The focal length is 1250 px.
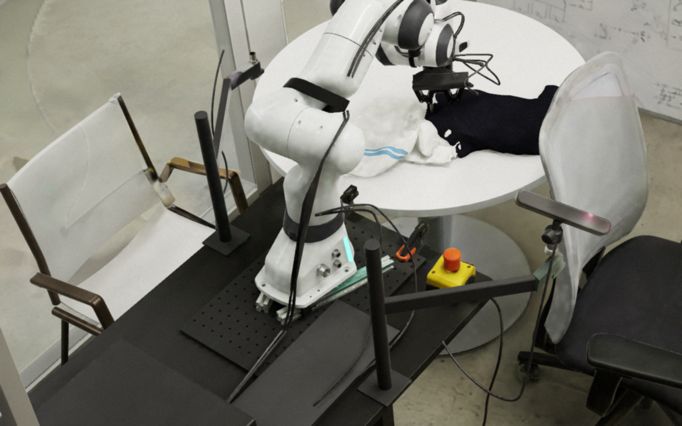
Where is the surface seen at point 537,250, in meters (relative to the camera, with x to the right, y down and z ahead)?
(0.600, 0.115, 3.818)

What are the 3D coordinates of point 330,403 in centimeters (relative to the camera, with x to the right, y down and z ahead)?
(-2.1, 36.5, 239.6)

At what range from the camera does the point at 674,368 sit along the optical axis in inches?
107.23

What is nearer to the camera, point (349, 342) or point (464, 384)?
point (349, 342)

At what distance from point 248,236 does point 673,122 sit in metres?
1.988

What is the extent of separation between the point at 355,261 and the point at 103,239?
952 mm

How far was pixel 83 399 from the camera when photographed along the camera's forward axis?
7.740 ft

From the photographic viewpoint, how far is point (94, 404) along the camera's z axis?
7.701 ft

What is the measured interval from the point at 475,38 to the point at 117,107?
3.253 feet

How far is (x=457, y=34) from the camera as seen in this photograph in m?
2.984

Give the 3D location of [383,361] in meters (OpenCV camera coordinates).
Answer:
(0.080, 0.280, 2.362)

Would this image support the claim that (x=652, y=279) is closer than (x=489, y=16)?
Yes

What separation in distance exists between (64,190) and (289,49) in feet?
2.440

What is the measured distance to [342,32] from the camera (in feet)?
7.872

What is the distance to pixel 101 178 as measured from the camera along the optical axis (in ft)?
10.802

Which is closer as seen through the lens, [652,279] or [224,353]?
[224,353]

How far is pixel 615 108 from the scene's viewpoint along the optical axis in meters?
2.932

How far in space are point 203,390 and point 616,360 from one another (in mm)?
948

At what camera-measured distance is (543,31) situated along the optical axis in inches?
135.35

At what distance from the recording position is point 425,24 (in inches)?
98.02

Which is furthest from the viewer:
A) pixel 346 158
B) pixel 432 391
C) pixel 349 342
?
pixel 432 391

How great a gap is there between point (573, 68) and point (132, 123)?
117.8 cm

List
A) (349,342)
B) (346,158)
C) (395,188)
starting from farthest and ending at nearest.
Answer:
1. (395,188)
2. (349,342)
3. (346,158)
